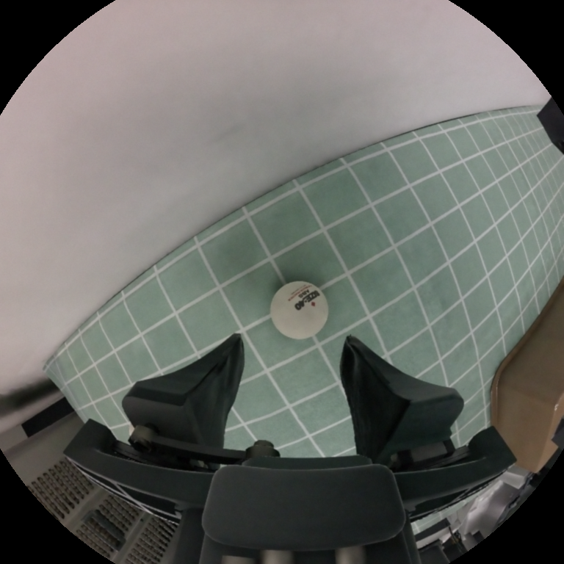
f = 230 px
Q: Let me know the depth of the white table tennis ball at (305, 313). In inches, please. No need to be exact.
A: roughly 5 in
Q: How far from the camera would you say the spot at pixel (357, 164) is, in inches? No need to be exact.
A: roughly 7 in
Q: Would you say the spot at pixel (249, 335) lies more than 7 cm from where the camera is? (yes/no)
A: yes
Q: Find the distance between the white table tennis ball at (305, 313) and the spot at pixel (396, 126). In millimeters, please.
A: roughly 188 mm
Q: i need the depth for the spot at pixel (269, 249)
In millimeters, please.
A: roughly 175 mm
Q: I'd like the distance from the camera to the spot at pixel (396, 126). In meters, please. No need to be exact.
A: roughly 0.16 m
